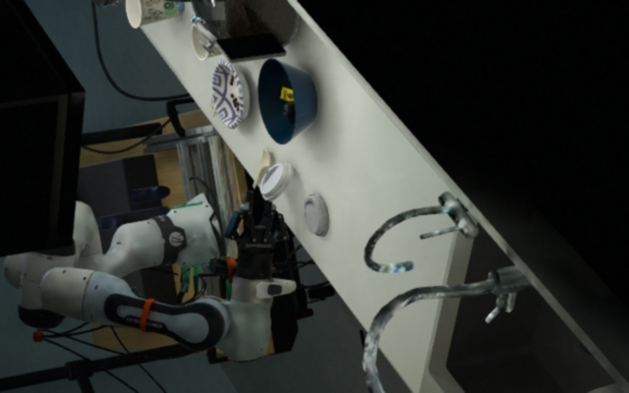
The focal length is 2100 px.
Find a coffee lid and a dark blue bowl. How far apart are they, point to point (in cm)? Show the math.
Coffee lid: at (317, 209), depth ≈ 425.7 cm
Dark blue bowl: at (269, 83), depth ≈ 430.4 cm
Difference across the image ≈ 27.8 cm
Depth difference = 430.4 - 425.7 = 4.7 cm
Straight-line distance = √(difference across the image² + depth difference²) = √(27.8² + 4.7²) = 28.2 cm
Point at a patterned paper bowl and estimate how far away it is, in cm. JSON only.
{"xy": [223, 109], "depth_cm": 459.2}
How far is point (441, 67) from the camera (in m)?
3.885
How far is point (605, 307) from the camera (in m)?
3.335
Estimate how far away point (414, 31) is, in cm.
397.9
